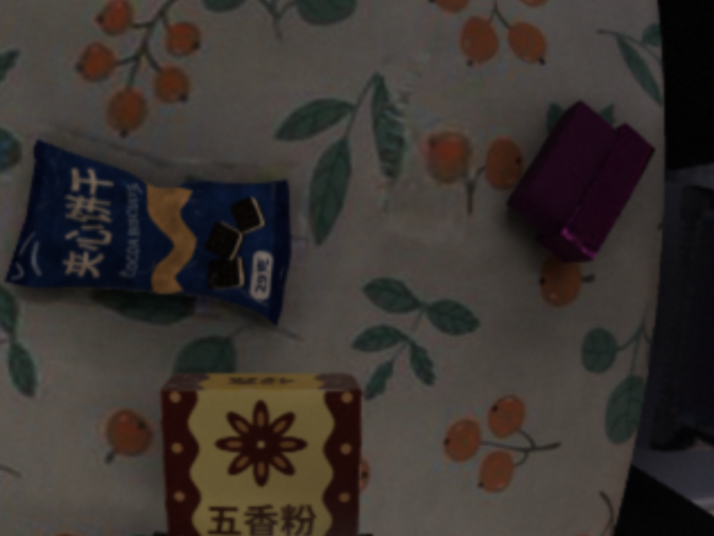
Depth comparison of the purple box at 577,193 and the spot at 685,329: the farther is the spot at 685,329.
The purple box at 577,193 and the blue snack bag at 120,225 sit about 0.193 m from each other.
The depth gap between the blue snack bag at 120,225 and the farther spot at 362,141 is 0.036 m.
The spot at 197,120 lies at a distance from the spot at 559,231 of about 0.165 m.
From the lens, the spot at 254,489 is about 0.154 m away.
The spot at 197,120 lies at roughly 0.244 m from the camera.
With the spot at 520,462 set to zero depth, the spot at 706,292 sits at 0.161 m.
Taking depth into account, the spot at 362,141 and the spot at 706,292 are 0.352 m apart.
